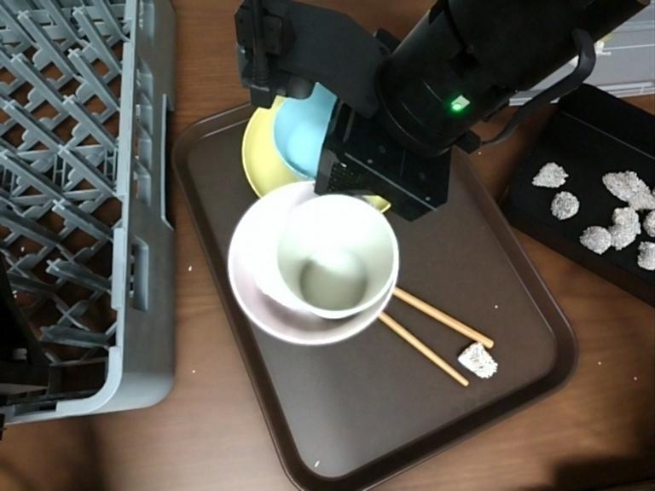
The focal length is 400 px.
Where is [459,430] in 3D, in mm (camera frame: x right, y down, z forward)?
(118, 166, 354)

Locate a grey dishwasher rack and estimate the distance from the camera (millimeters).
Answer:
[153, 37], 428 millimeters

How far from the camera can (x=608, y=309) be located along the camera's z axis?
404mm

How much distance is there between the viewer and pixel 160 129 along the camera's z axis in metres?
0.415

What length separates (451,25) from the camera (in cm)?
16.6

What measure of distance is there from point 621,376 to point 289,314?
33.1 cm

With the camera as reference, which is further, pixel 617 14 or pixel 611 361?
pixel 611 361

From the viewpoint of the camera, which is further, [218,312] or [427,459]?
[218,312]

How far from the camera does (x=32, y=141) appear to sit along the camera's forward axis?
438 millimetres

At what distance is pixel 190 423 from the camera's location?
0.364 m

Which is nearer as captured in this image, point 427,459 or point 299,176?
point 427,459

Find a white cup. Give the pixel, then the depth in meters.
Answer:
(341, 233), 0.294 meters

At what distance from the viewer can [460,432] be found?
13.85 inches

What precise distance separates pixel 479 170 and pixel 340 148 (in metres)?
0.308

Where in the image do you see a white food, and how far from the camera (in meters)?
[628,218], 0.421 meters

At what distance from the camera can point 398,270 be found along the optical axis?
1.342 ft

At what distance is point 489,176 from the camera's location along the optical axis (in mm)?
450

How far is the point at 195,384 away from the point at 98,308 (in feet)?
0.415

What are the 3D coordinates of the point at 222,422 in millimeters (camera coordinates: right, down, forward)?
(-97, 163, 365)

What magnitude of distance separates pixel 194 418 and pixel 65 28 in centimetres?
46.7

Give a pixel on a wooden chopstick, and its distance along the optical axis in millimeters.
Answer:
(434, 313), 388 millimeters
